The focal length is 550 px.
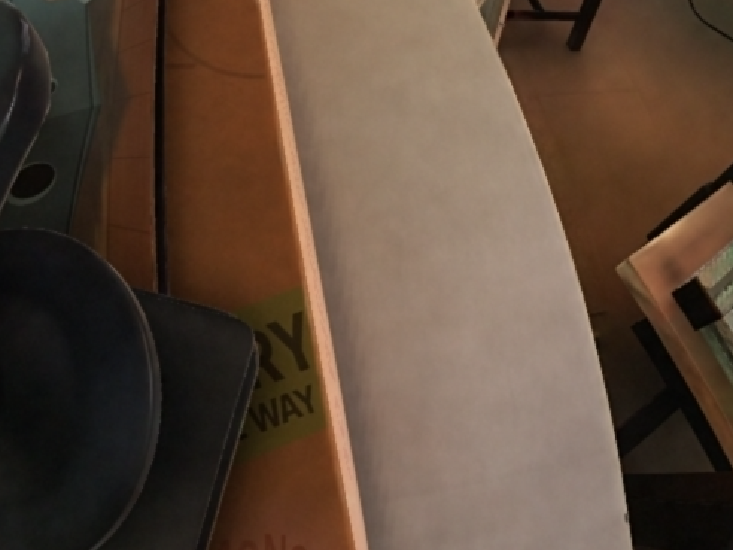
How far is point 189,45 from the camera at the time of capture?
121mm

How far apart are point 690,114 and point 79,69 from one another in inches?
73.66

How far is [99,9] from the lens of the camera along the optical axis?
4.52 inches

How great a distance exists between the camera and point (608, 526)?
13.3 cm

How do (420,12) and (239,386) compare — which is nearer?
(239,386)

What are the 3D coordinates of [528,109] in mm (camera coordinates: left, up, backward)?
(-474, 478, -1500)

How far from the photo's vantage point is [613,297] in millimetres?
1303

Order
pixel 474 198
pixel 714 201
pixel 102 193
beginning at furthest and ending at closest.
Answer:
pixel 714 201 → pixel 474 198 → pixel 102 193

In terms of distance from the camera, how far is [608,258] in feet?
4.397

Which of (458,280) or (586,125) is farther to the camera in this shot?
(586,125)

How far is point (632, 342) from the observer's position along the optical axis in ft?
4.144

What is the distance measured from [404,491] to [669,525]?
62.8 cm

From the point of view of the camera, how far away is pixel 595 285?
4.311ft

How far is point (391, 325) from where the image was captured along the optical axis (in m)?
0.153

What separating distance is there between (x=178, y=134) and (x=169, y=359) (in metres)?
0.054

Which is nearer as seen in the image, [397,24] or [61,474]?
[61,474]

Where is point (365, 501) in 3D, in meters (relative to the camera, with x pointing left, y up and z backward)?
(-0.001, -0.060, -0.136)

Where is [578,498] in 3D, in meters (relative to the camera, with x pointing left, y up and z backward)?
(-0.060, -0.061, -0.136)

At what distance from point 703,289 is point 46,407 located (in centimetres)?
43.0

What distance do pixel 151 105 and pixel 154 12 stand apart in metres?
0.030

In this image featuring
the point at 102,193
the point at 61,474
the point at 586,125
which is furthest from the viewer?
the point at 586,125

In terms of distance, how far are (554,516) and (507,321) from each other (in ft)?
0.187

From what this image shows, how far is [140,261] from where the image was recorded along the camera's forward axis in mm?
92
